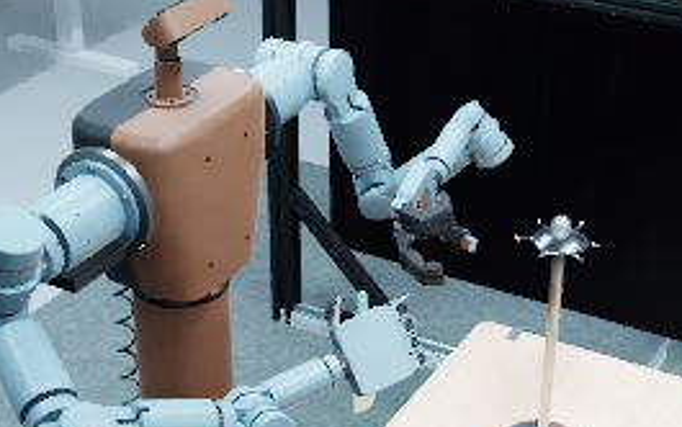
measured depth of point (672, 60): 11.6 feet
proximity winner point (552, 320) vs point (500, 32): Point (552, 320)
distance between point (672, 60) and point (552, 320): 4.6 feet
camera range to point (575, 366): 8.6 feet
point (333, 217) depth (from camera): 13.8 feet
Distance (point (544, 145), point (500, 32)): 1.0 feet
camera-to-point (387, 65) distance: 12.8 feet
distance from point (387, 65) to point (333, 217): 1.7 feet
